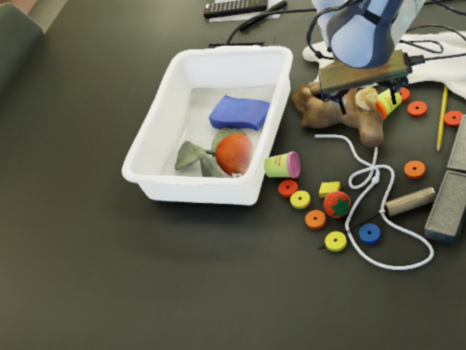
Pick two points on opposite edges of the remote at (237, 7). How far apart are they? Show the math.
Actual size ≈ 16.3 cm
Opposite edges: (203, 12), (267, 3)
Apparent size = √((267 - 203)² + (12 - 3)²) = 65 px
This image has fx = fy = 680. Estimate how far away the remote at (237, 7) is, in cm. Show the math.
Depth = focal length × actual size / apparent size = 680 × 16.3 / 65 = 170.5 cm
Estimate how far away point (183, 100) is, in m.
1.476
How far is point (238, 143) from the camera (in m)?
1.281
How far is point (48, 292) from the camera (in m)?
1.265
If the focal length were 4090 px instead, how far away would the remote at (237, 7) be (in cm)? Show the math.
Depth = focal length × actual size / apparent size = 4090 × 16.3 / 65 = 1025.6 cm
